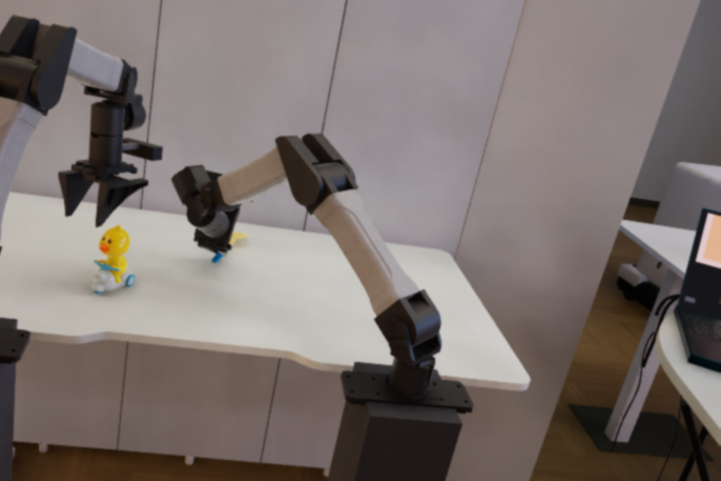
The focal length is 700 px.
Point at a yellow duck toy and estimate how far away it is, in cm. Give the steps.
Pixel: (114, 247)
Edge pixels: (106, 230), (113, 289)
Apparent span = √((113 - 106)² + (289 - 230)²) = 59 px
Physical span ≈ 11.0 cm
Depth = focal length × physical span / apparent span = 700 × 11.0 / 59 = 130.5 cm
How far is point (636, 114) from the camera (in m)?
1.643
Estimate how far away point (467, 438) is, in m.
1.991
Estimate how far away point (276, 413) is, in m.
1.950
